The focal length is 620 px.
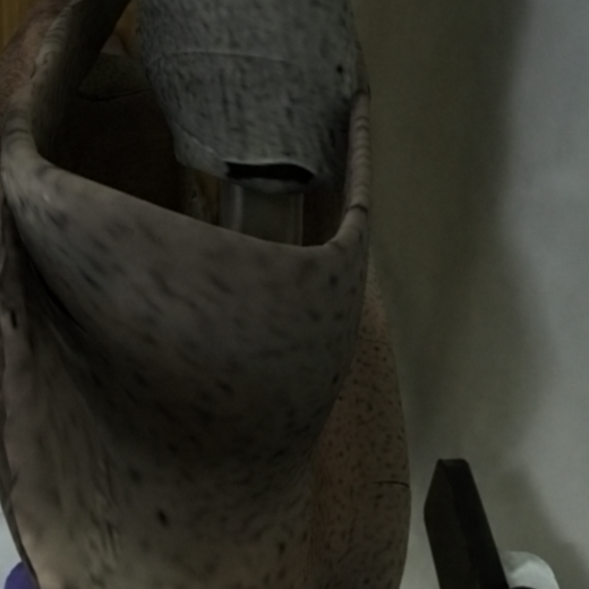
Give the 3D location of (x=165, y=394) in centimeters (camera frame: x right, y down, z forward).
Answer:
(-1.8, 1.4, 8.4)

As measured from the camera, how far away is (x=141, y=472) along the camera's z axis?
0.270 feet

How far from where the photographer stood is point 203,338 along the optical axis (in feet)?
0.268

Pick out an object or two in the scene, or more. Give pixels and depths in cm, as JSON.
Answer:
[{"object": "brown towel", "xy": [273, 409], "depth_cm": 9.4}]

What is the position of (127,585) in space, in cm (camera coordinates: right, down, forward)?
(-2.0, 3.6, 6.8)

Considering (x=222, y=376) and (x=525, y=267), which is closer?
(x=222, y=376)

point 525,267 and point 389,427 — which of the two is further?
point 389,427

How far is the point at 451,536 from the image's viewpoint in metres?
0.123

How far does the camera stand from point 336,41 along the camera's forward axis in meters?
0.114

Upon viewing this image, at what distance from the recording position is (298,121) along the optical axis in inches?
4.76

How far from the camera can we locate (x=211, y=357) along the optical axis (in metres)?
0.083

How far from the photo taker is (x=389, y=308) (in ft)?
0.935

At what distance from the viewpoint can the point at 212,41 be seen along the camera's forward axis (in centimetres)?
11.1

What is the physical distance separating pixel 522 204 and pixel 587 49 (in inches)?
1.97

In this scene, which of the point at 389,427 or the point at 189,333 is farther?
the point at 389,427

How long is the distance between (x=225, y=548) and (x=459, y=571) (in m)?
0.050

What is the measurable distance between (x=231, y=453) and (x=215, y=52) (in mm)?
74
